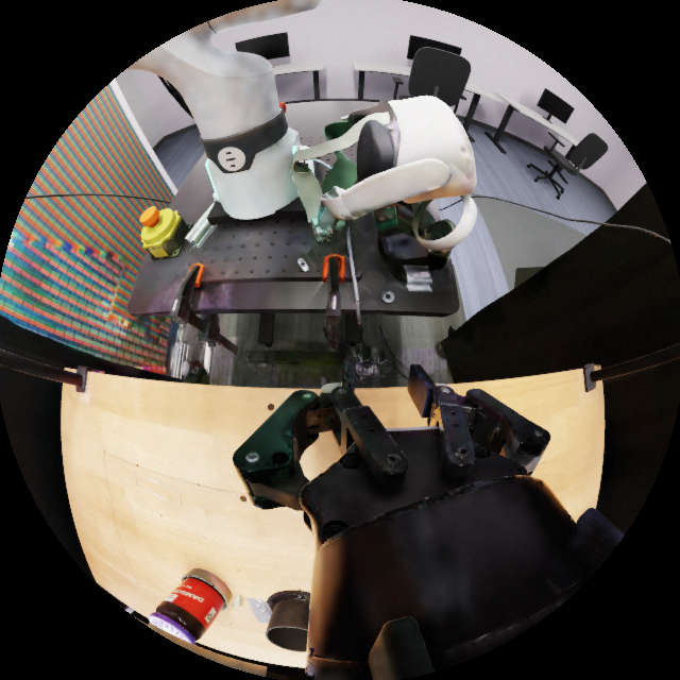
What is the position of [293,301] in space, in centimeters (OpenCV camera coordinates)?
(-6.6, -5.5, 33.1)

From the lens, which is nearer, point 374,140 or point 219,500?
point 374,140

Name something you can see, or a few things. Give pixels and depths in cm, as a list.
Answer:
- emergency stop button (167, 244): 33.3 cm
- off-white ring (435, 235): 28.4 cm
- white rounded casing (392, 137): 15.7 cm

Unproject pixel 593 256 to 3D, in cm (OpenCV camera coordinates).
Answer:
(54.5, -17.9, 27.7)

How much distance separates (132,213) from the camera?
25.85 inches

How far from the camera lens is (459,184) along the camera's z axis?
17.4cm

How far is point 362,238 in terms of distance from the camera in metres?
0.36

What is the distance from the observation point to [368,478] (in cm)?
7.1

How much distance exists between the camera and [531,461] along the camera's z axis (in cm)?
7.1

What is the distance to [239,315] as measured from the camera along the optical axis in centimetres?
123.4

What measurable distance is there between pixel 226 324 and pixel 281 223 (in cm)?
101.6

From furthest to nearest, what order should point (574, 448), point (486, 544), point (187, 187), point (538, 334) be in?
point (538, 334)
point (187, 187)
point (574, 448)
point (486, 544)

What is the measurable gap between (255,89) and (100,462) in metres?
0.62

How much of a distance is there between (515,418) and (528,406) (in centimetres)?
27.6

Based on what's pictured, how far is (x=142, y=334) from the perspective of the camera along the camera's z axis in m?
0.83

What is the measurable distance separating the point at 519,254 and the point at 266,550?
210.0 cm

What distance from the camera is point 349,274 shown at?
0.33 metres

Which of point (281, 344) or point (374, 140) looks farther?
point (281, 344)
